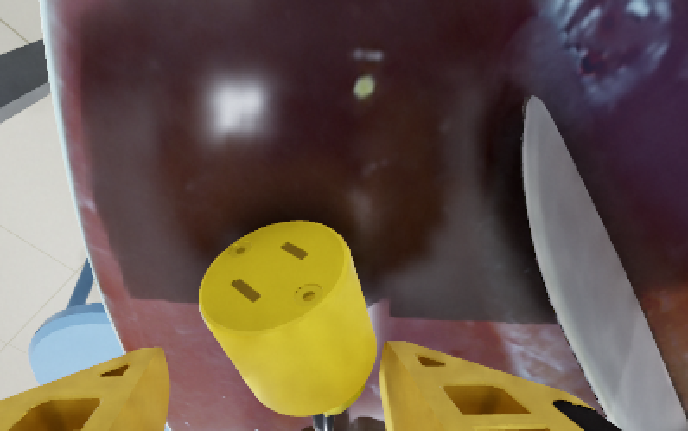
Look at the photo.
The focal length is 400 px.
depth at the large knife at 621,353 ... 10 cm.
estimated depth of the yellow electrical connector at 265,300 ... 7 cm.
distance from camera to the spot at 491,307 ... 11 cm.
